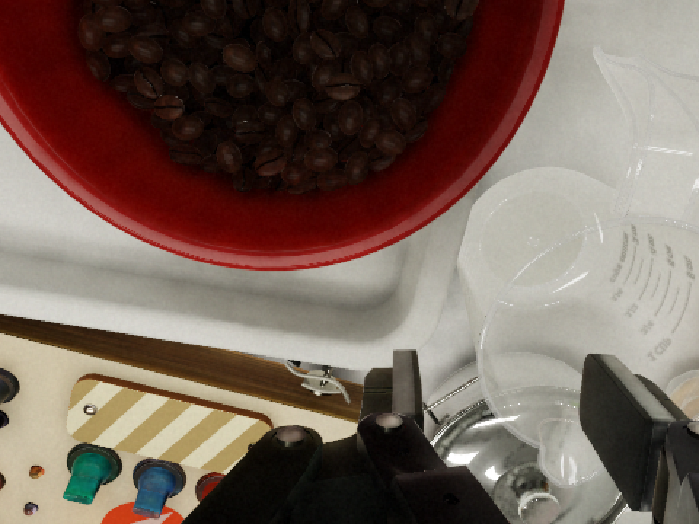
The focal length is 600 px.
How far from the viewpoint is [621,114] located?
0.756 ft

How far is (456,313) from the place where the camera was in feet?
0.873

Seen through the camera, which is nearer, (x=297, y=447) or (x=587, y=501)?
(x=297, y=447)

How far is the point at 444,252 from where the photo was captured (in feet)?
0.721

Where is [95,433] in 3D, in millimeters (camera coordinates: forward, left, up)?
(249, 104, -70)

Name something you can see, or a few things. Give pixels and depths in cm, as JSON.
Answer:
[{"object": "clear measuring cup", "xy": [586, 281], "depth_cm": 25.5}]

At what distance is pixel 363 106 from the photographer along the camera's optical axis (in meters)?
0.196

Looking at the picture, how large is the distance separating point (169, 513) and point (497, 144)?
21.8cm

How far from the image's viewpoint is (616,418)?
0.442 ft

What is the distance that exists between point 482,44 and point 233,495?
0.482ft

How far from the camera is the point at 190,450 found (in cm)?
25.3

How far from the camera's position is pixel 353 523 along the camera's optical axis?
0.112 m

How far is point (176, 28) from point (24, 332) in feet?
0.436

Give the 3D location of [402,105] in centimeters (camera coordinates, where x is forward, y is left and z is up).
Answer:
(19.0, -1.7, 5.0)

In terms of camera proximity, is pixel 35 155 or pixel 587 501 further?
pixel 587 501

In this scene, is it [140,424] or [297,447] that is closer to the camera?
[297,447]

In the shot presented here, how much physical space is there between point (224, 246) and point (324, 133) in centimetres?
4.9

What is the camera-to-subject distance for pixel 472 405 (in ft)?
0.786
